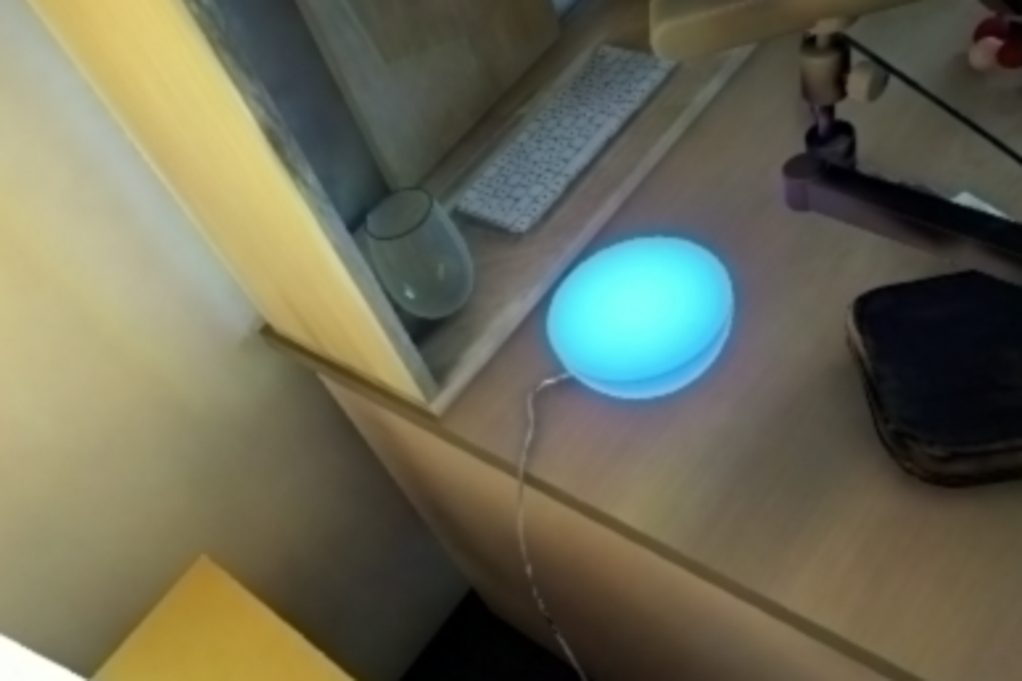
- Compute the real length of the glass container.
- 12.2 centimeters.
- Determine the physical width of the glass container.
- 8.1 centimeters.
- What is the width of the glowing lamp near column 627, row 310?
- 14.4 centimeters.
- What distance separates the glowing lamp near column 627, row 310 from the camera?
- 68.6 centimeters.
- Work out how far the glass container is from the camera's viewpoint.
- 76.1 centimeters.
